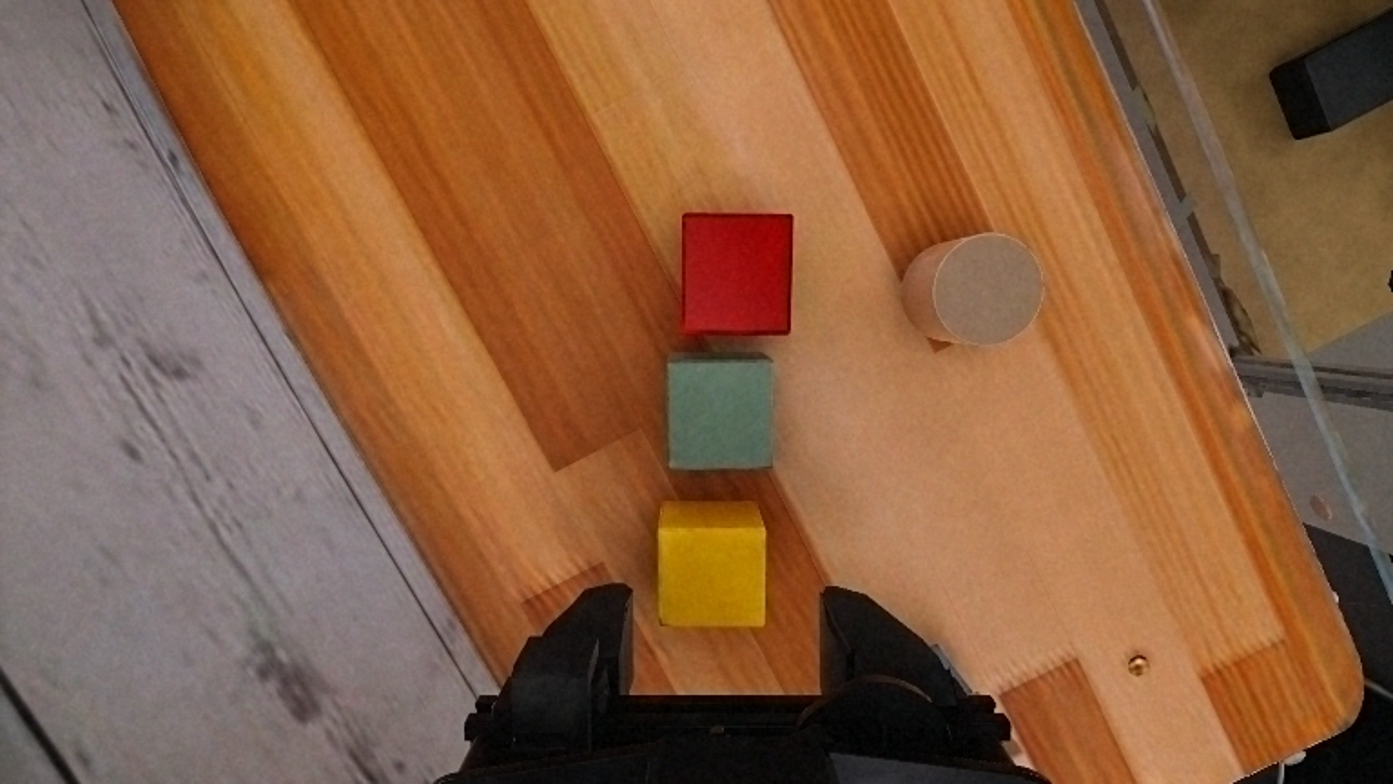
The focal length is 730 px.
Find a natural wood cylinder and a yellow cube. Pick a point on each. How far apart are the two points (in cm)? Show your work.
Natural wood cylinder: pixel (991, 273), depth ≈ 18.7 cm
Yellow cube: pixel (722, 576), depth ≈ 19.8 cm
Offset in the image plane ≈ 10.6 cm
Depth offset = 19.8 - 18.7 = 1.1 cm
Straight-line distance = sqrt(offset in the image plane^2 + depth offset^2) = sqrt(10.6^2 + 1.1^2) = 10.7 cm
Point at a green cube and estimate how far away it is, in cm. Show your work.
Position in the image: (733, 423)
Edges: (720, 352), (720, 470)
Size in the image = 470 - 352 = 118 px
Actual size ≈ 3.3 cm
Depth = focal length * actual size / size in the image = 730 * 3.3 / 118 = 20.4 cm
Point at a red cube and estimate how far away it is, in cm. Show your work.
Position in the image: (746, 291)
Edges: (736, 335), (738, 212)
Size in the image = sqrt((738 - 736)^2 + (335 - 212)^2) = 123 px
Actual size ≈ 3.1 cm
Depth = focal length * actual size / size in the image = 730 * 3.1 / 123 = 18.4 cm
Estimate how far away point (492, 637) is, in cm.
23.1
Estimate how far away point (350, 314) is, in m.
0.218
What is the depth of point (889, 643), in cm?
14.5
